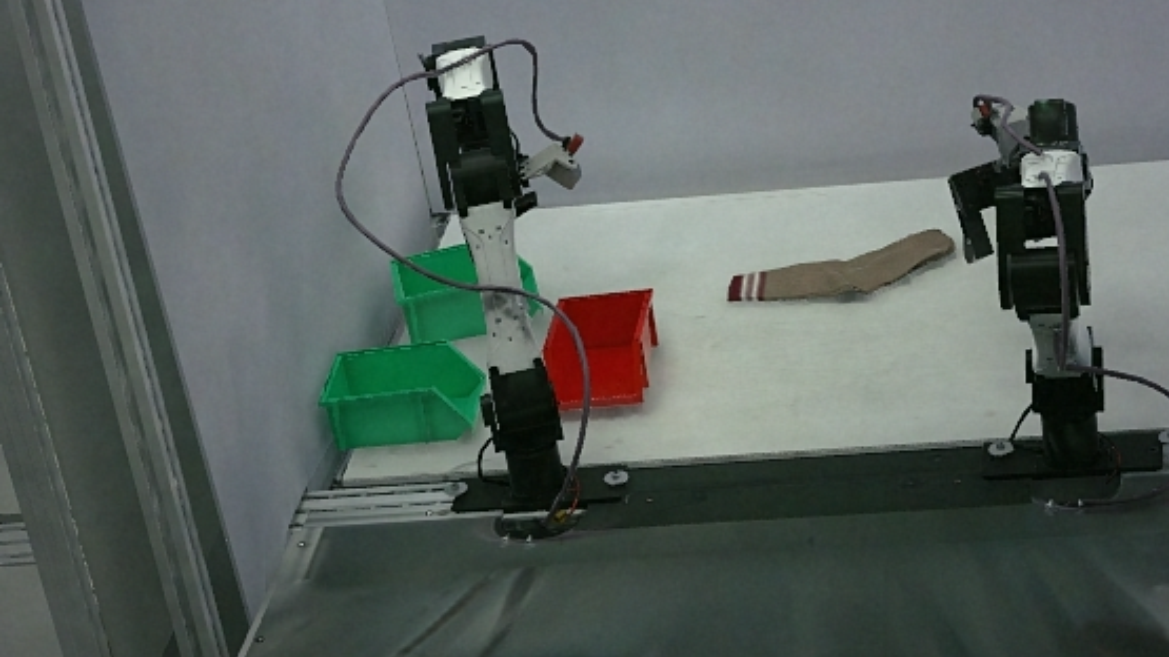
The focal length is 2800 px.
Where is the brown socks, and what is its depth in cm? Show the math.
Location: (866, 266)
Edges: (746, 296), (947, 248)
Apparent span = √((947 − 746)² + (296 − 248)²) = 207 px
Real span ≈ 26.9 cm
Distance from the camera = focal length × real span ÷ apparent span = 2800 × 26.9 ÷ 207 = 363.9 cm
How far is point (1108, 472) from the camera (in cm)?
310.5
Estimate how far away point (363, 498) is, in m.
3.30
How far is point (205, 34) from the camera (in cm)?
312.1
